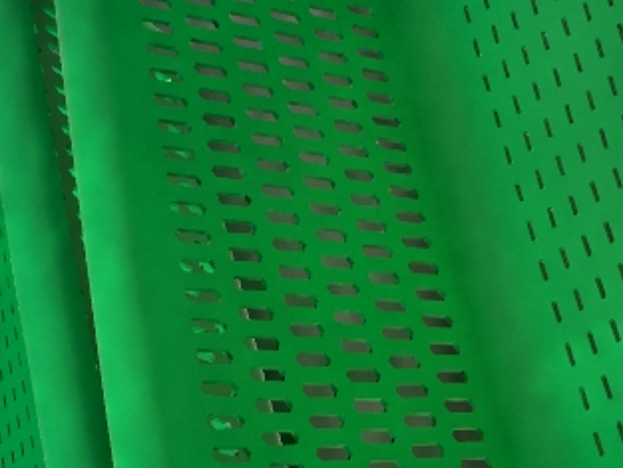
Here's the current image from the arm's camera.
Question: Need depth of the point at (104,118) from the camera.
Options: 18.4 cm | 27.9 cm | 42.4 cm | 12.1 cm
Answer: 27.9 cm

Question: Okay, the green basket at (10,401) versus the point at (371,88): which one's closer to the camera?
Options: the point at (371,88) | the green basket at (10,401)
Answer: the point at (371,88)

Question: The point at (426,130) vs the point at (28,333), which is nearer the lens?
Options: the point at (28,333) | the point at (426,130)
Answer: the point at (28,333)

Question: How much more remote from the camera is the point at (444,293) than the point at (168,423)?
Options: 11.4 cm | 5.8 cm
Answer: 5.8 cm

